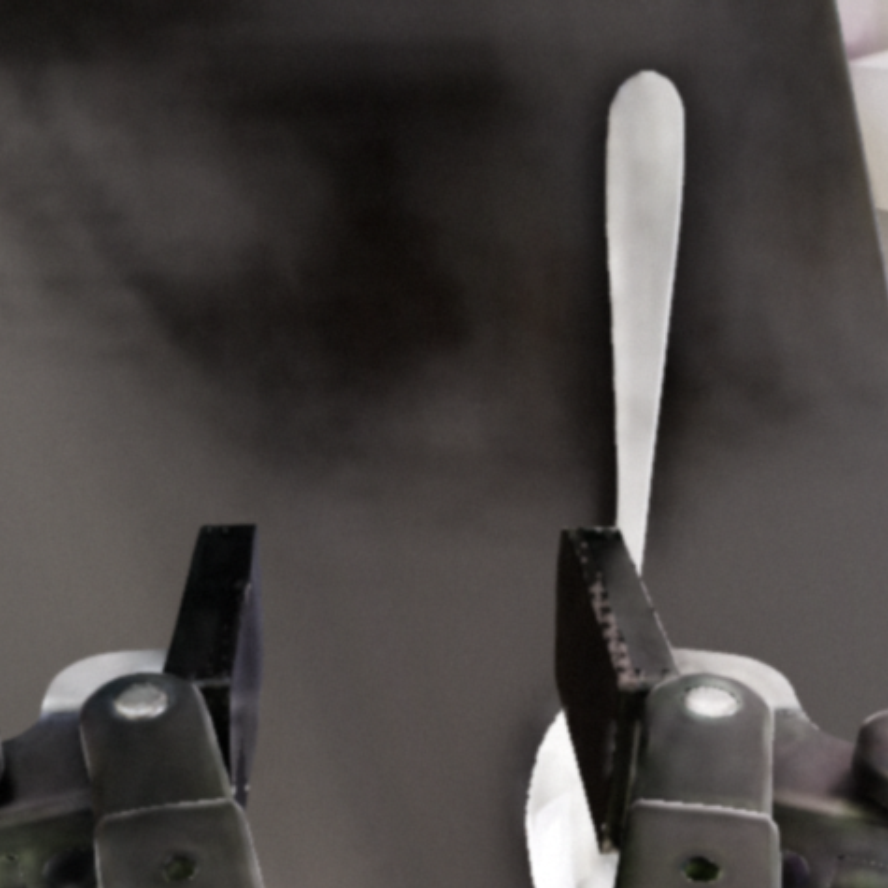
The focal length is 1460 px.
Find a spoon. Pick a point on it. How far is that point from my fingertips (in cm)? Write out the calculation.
Where the fingertips would meet: pixel (407, 593), depth ~ 18.3 cm
Spoon: pixel (634, 161), depth ~ 26.1 cm
Ahead = object depth - fingertip depth = 26.1 - 18.3 = 7.8 cm
Right of the fingertips ~ 4.3 cm
Down from the fingertips ~ -7.4 cm
Straight-line distance = sqrt(ahead**2 + right**2 + down**2) = sqrt(7.8**2 + 4.3**2 + (-7.4)**2) = 11.6 cm
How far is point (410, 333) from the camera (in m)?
0.275
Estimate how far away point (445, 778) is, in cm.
30.5
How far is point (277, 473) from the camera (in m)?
0.284
